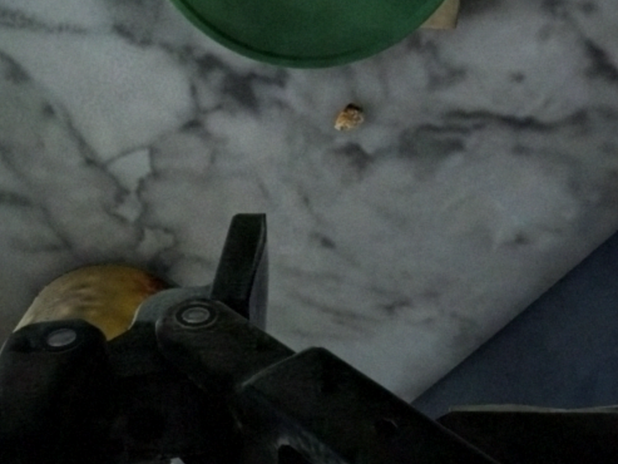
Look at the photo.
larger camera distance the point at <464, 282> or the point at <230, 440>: point at <464, 282>
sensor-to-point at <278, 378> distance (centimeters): 9.1
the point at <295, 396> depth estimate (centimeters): 8.7
